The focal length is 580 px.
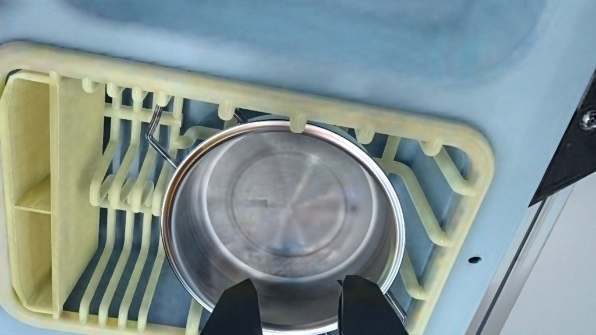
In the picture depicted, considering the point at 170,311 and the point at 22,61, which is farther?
the point at 170,311

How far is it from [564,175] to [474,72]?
11.4 centimetres

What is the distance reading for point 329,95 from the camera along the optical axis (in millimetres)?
204

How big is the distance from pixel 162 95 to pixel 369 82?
7.2 centimetres

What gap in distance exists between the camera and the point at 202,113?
0.265 m

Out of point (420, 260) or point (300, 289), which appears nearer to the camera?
point (420, 260)

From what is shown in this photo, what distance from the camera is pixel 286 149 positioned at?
252 millimetres

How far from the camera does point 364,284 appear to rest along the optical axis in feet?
0.527

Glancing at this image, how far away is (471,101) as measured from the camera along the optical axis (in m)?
0.206

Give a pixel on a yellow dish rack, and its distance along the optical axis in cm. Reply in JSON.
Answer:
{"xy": [68, 81], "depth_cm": 20.2}

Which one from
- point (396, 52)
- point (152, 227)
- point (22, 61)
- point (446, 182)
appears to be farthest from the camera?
point (152, 227)

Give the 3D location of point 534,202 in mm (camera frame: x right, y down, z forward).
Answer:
(121, 18, 296)

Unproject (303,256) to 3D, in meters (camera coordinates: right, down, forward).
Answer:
(0.003, 0.042, 0.272)

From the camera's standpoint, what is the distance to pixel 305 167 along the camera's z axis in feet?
0.834

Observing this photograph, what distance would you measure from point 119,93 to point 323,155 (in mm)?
92

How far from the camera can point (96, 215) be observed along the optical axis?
26.9 centimetres

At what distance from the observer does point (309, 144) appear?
25.0cm
